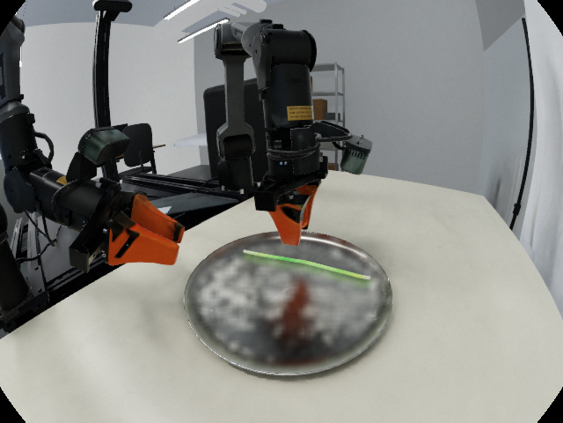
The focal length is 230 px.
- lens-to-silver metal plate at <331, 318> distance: 23.1 cm
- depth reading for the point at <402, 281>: 27.8 cm
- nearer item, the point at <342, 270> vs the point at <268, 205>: the point at <268, 205>
